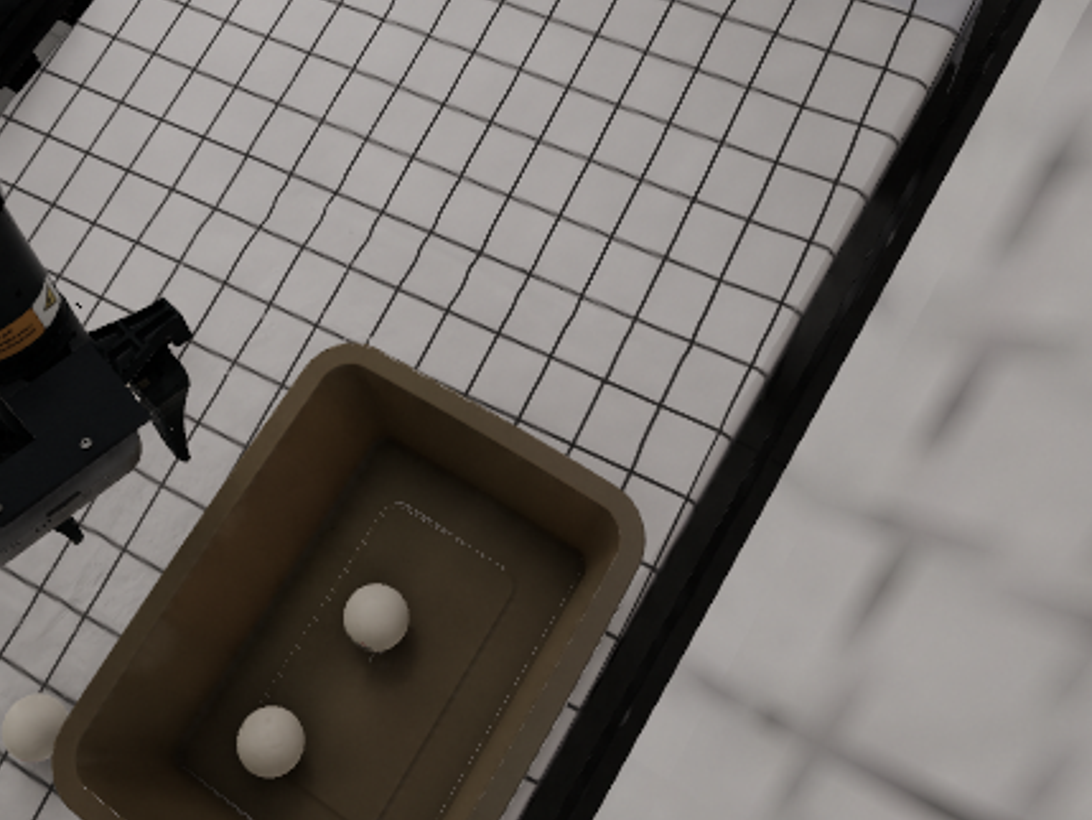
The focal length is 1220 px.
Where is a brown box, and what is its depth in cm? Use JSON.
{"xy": [380, 452], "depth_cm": 80.3}
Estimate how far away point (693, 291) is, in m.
0.81
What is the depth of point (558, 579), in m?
0.75
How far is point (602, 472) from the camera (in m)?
0.78
